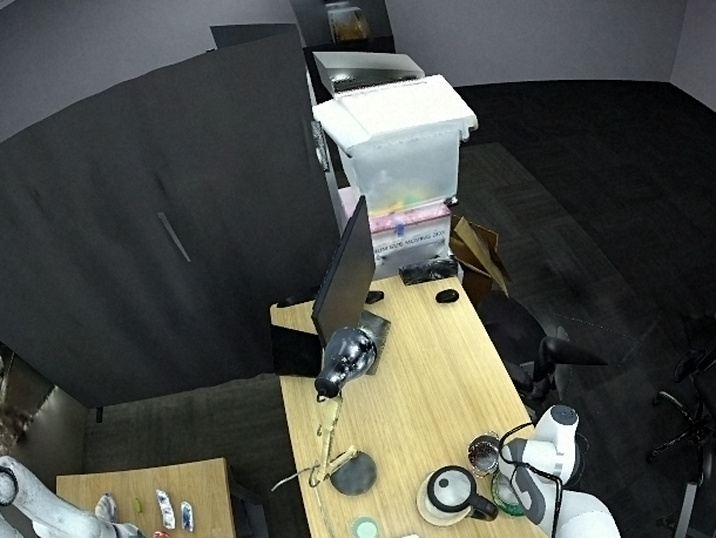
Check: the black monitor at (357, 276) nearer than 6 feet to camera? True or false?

true

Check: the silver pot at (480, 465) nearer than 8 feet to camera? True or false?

true

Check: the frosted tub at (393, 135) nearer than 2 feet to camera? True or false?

false

